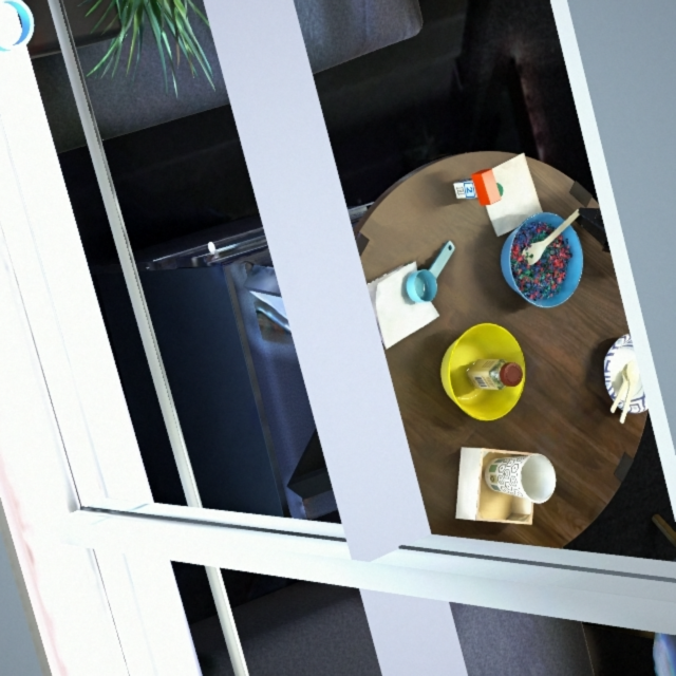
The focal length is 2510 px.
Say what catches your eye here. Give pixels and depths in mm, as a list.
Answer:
- potted plant (174, 21): 4671 mm
- yellow bowl (486, 407): 4598 mm
- teal measuring scoop (423, 280): 4550 mm
- patterned paper cup (511, 479): 4553 mm
- spoon (537, 247): 4654 mm

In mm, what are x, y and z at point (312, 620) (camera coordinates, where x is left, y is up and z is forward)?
(54, -591, 5256)

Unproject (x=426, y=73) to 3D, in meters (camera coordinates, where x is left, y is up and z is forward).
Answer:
(-0.206, 0.617, 5.869)

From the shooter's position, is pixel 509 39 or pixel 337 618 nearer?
pixel 337 618

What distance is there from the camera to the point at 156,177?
5.452 m

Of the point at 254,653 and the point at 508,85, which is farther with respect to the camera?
the point at 508,85

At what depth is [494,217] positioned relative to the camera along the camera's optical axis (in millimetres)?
4645

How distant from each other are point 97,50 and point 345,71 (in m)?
0.942

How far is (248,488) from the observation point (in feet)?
16.583

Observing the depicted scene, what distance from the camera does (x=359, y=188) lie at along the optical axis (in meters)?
5.759

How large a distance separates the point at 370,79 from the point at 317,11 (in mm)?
562

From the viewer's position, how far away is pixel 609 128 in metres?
2.737

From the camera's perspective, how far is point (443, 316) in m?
4.581

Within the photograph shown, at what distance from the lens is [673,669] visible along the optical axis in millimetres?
5703

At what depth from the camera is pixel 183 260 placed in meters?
5.011

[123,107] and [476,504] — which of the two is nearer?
[476,504]

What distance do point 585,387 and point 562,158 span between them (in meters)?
1.432

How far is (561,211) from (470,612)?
43.77 inches
